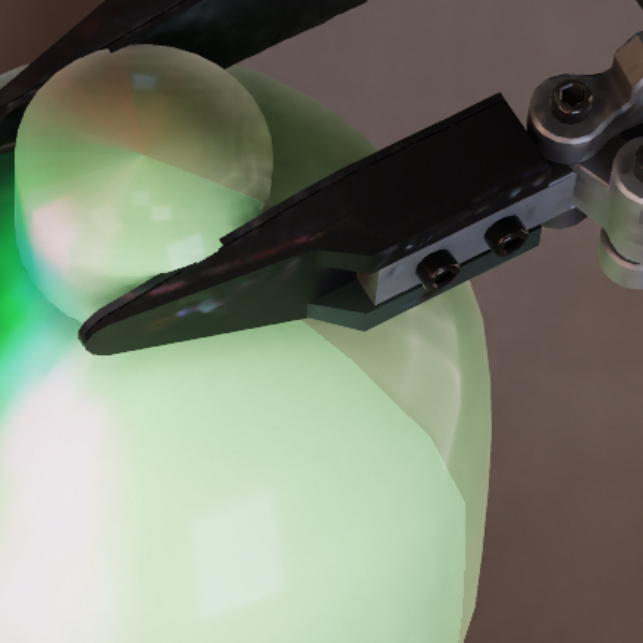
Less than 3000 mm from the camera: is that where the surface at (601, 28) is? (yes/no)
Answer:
Yes
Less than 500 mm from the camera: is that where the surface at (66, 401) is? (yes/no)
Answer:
No
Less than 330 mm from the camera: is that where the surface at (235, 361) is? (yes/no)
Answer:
No
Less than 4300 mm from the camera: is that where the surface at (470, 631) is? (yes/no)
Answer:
Yes
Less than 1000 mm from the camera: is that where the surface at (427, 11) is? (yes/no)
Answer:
No
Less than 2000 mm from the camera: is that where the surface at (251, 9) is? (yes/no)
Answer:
Yes
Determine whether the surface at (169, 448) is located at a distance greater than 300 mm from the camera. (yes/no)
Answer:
Yes
